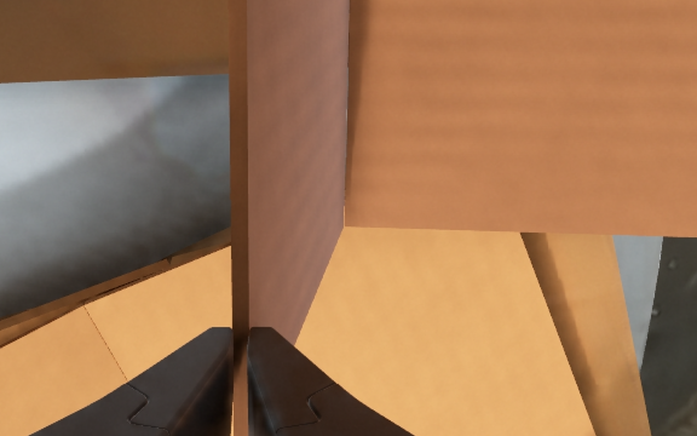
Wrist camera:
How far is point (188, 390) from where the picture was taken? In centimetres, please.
The depth is 12.7 centimetres.
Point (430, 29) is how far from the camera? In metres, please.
Close to 0.266 metres.
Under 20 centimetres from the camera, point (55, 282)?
No.
